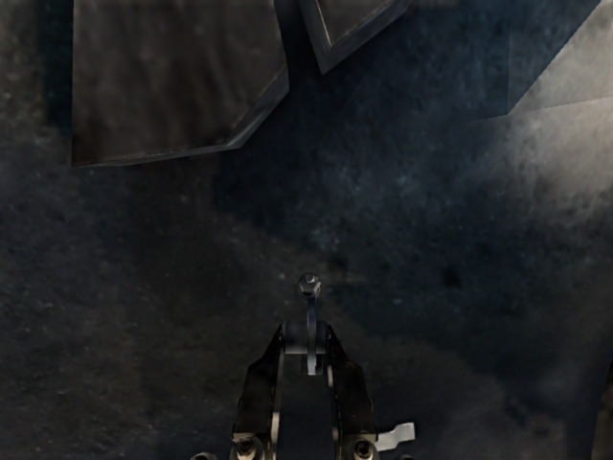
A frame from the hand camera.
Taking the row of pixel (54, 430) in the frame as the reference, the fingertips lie above it.
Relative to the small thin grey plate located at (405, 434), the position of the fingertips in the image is higher.
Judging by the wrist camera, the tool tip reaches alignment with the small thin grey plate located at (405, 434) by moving down.
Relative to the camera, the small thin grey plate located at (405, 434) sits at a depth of 23 centimeters.
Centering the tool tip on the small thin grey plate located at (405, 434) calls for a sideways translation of 8 centimeters right.
